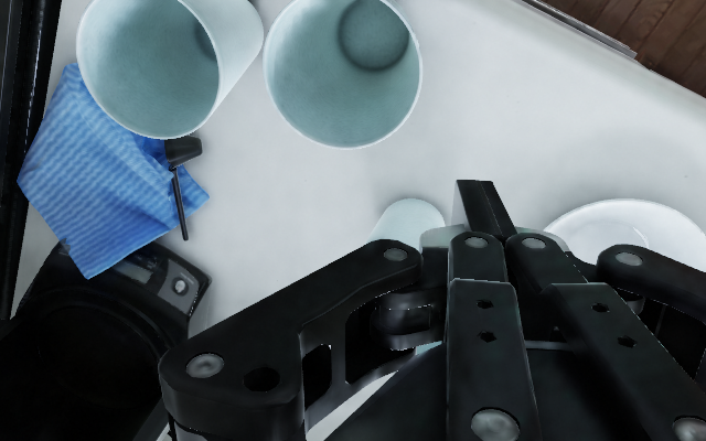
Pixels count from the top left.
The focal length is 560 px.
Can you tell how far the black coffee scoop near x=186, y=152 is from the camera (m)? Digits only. 0.470
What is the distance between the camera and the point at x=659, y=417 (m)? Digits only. 0.074
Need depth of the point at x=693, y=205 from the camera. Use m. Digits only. 0.438
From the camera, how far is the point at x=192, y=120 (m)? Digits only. 0.357
